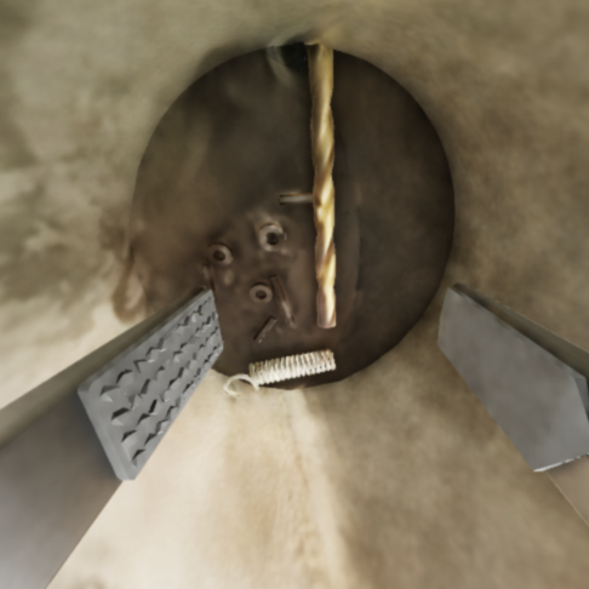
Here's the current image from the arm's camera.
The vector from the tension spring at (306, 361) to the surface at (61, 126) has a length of 12 cm.
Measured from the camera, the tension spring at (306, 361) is 14 cm away.
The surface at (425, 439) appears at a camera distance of 11 cm.
